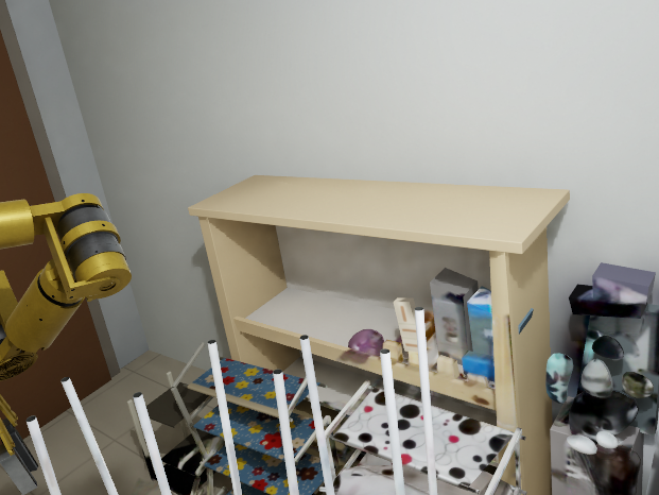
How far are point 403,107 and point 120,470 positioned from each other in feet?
6.026

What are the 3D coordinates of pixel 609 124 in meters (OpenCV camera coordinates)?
(0.677, -0.302, 1.574)

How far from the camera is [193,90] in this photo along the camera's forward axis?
233.1cm

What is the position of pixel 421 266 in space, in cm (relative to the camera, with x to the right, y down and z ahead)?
(29.5, 5.9, 204.3)

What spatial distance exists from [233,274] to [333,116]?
2.190ft

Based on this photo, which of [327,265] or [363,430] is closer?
[363,430]

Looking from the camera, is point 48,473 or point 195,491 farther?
point 195,491

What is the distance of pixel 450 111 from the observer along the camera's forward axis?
5.851ft

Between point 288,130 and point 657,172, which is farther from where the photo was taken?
point 288,130

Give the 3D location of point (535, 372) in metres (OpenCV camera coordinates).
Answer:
(0.575, 0.351, 1.824)

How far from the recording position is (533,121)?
1670 mm

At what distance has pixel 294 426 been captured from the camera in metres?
1.992

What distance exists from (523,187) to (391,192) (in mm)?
370

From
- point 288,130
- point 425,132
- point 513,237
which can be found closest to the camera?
point 513,237

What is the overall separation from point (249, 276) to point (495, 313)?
0.992m

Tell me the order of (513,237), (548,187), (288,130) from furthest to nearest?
(288,130)
(548,187)
(513,237)

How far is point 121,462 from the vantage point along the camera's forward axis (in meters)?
2.520

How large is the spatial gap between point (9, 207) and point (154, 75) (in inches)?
69.50

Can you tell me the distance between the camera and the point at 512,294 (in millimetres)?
1597

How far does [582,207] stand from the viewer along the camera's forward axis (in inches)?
66.74

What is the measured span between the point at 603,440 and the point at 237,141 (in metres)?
1.519

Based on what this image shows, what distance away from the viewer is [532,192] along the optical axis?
1710 mm

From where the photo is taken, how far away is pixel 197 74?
228.4 centimetres
